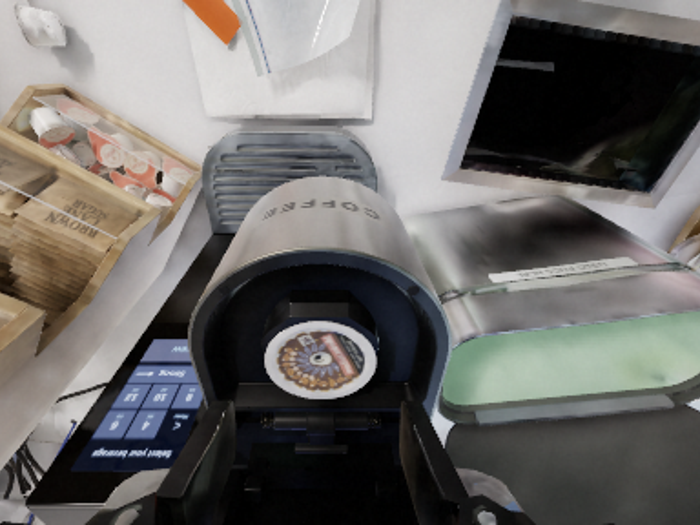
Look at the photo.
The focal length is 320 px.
the spot at pixel (152, 212) or the spot at pixel (104, 281) nearer camera = spot at pixel (104, 281)
the spot at pixel (536, 487) depth from viewpoint (millimetres) = 276
the spot at pixel (584, 347) z-depth (millimetres) = 350
depth at the spot at pixel (622, 285) (millimetres) = 270
true distance the spot at pixel (699, 504) to the spot at pixel (467, 420) (millimetres) = 167
Euclidean the spot at pixel (104, 281)–the spot at pixel (536, 487) (millimetres) = 378
the spot at pixel (467, 420) range from camera (millimetres) = 306
